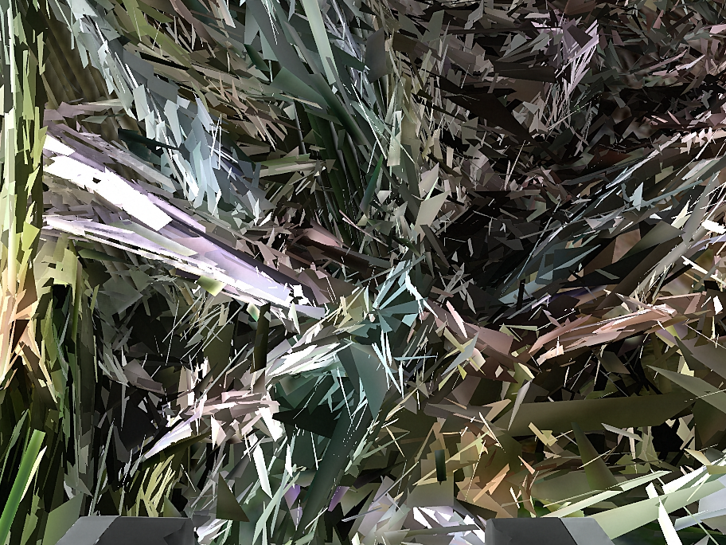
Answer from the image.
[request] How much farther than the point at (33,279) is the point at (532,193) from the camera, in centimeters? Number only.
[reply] 28.0
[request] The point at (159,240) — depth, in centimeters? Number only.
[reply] 40.2
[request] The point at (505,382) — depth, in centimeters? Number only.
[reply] 48.3
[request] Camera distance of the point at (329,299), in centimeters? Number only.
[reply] 47.3
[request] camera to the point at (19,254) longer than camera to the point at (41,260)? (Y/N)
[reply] N
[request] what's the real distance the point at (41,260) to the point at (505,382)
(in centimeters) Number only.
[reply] 34.0
